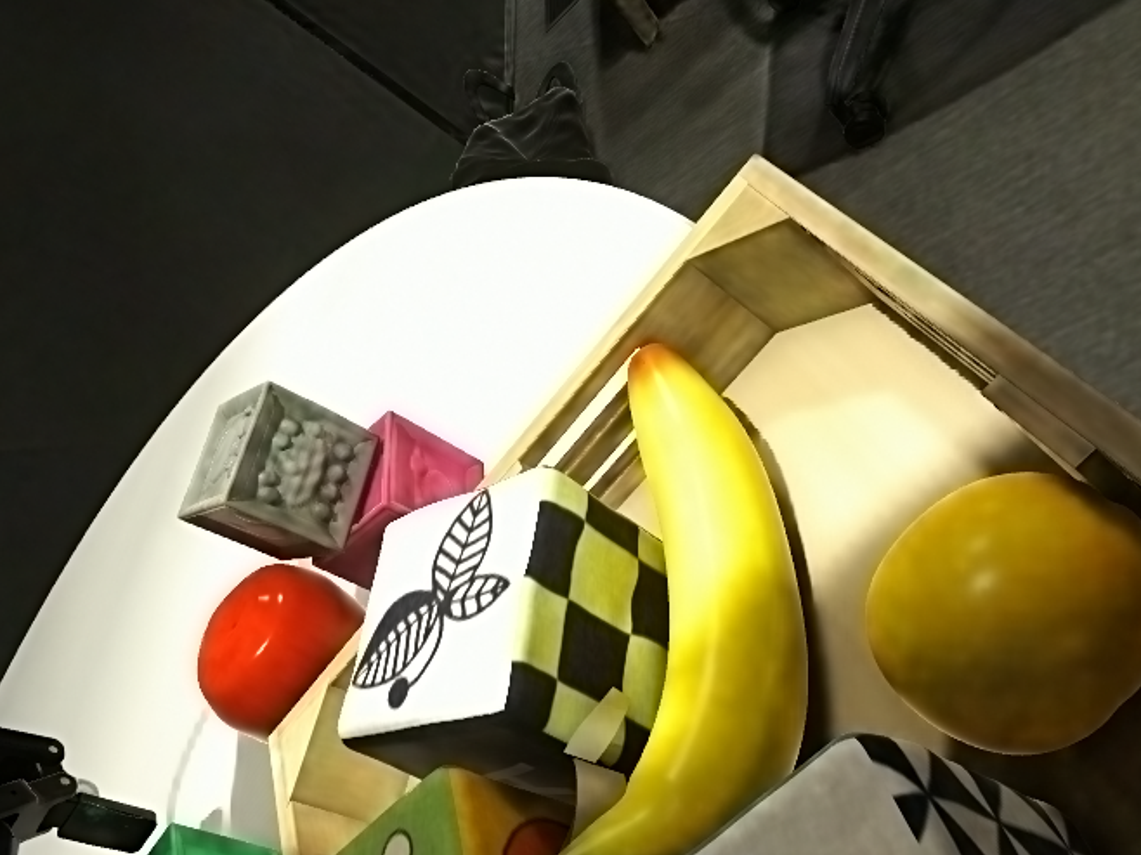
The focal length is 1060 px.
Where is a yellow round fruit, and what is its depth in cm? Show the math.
Position in the image: (984, 581)
Opposite edges: (917, 713), (1124, 506)
Size in the image = √((1124 - 917)² + (713 - 506)²) = 293 px
Actual size ≈ 5.9 cm
Depth = focal length · actual size / size in the image = 1060 · 5.9 / 293 = 21.3 cm
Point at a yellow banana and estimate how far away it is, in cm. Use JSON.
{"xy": [748, 580], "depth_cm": 29.1}
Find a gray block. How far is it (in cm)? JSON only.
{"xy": [286, 453], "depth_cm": 42.8}
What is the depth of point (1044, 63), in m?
1.304
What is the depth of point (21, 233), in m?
1.382
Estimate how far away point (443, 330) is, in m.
0.575
